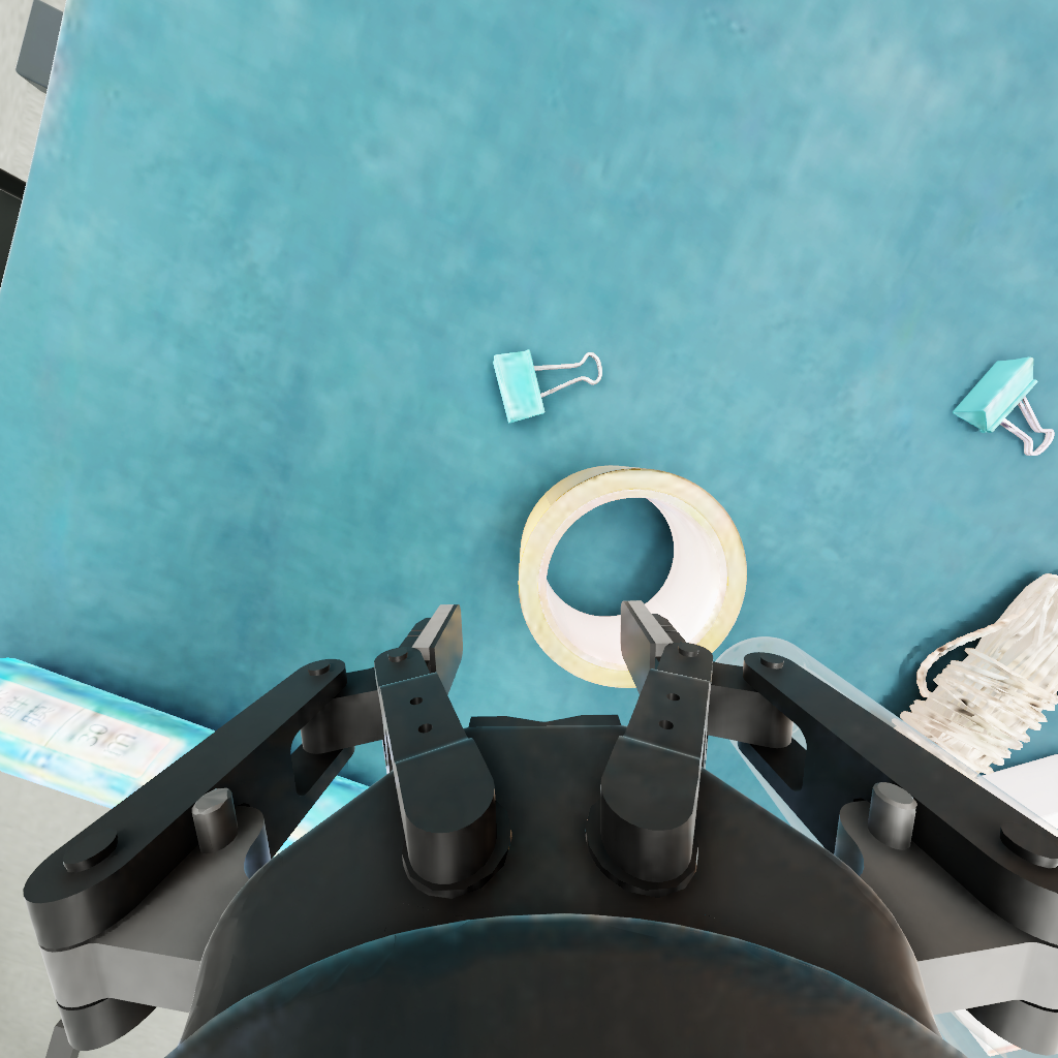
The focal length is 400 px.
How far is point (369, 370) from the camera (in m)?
0.212
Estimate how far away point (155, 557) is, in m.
0.229
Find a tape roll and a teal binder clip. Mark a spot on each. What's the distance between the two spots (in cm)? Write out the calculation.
Tape roll: pixel (688, 597), depth ≈ 20.2 cm
Teal binder clip: pixel (525, 397), depth ≈ 20.5 cm
Gap in the image plane ≈ 13.2 cm
Depth gap = 20.5 - 20.2 = 0.3 cm
Straight-line distance = √(gap in the image plane² + depth gap²) = √(13.2² + 0.3²) = 13.2 cm
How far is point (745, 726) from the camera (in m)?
0.098
